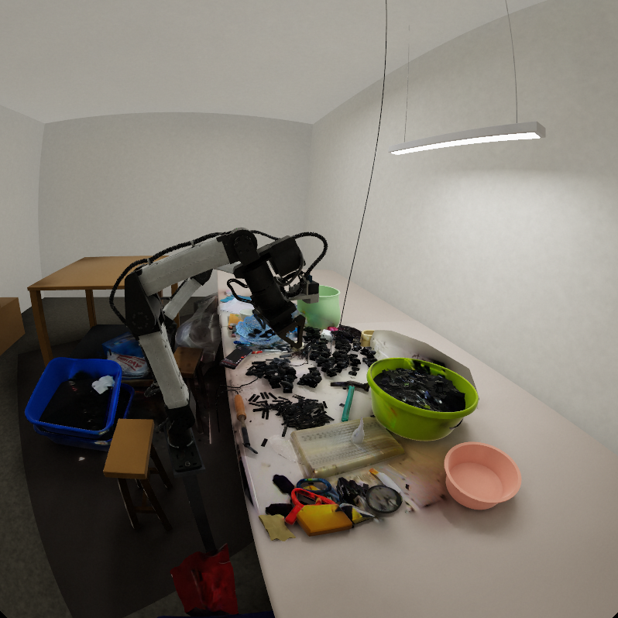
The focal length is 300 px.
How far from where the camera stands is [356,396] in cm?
102.3

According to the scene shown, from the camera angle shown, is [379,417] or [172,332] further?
[172,332]

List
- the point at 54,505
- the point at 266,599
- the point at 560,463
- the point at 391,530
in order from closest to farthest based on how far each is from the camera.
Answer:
the point at 391,530, the point at 560,463, the point at 266,599, the point at 54,505

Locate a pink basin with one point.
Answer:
(482, 466)

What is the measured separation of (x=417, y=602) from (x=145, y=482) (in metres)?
0.98

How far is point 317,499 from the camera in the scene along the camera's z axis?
576 mm

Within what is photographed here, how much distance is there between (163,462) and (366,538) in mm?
1303

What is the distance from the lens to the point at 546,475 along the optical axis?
23.78 inches

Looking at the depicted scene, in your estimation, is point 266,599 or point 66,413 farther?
point 66,413

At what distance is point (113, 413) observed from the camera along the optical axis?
1.30m

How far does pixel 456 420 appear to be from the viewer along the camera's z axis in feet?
2.44

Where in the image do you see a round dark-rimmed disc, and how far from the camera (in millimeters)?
(386, 496), 600 millimeters

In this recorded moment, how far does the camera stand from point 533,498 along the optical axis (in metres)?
0.54

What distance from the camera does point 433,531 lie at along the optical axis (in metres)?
0.50

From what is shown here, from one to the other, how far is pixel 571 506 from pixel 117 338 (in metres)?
2.75

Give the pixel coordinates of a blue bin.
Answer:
(63, 369)

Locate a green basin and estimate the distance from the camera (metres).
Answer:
(387, 414), 0.804 metres

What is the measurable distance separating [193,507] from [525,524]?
0.94 metres

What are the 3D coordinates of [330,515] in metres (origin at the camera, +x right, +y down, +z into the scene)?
(0.044, 0.434, 0.533)

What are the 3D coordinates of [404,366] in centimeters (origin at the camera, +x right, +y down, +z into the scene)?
(34.6, 21.0, 104.6)

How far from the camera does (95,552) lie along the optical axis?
0.75 m
